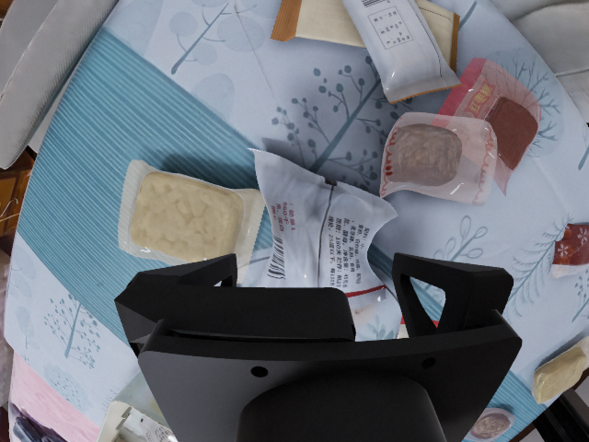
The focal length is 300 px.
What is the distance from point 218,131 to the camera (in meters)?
0.21

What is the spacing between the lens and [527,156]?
7.72 inches

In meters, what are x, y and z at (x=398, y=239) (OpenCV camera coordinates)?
(0.078, 0.014, 0.219)

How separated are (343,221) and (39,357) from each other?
1.452 ft

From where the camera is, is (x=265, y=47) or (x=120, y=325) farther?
(x=120, y=325)

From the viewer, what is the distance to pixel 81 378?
28.4 cm

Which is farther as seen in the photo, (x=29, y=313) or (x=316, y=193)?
(x=29, y=313)

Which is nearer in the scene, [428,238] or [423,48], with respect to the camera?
[423,48]

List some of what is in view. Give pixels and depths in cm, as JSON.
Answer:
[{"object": "yellow pastry packet", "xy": [148, 200], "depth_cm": 19.5}, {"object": "reddish-brown snowflake packet", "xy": [567, 260], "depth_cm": 20.7}, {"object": "clear snack packet", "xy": [452, 150], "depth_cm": 18.2}, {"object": "white snack bag", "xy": [337, 226], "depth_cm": 16.9}]

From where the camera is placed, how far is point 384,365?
62 millimetres

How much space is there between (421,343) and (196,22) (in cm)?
24.1

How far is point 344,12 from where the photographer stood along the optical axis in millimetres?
169

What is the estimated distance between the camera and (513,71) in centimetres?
18.1

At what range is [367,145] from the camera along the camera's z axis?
20.5 cm

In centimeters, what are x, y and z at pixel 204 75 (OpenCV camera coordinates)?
(-6.5, -10.6, 19.8)

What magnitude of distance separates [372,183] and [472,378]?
0.16 meters

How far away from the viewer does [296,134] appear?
206 mm

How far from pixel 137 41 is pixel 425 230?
10.73 inches
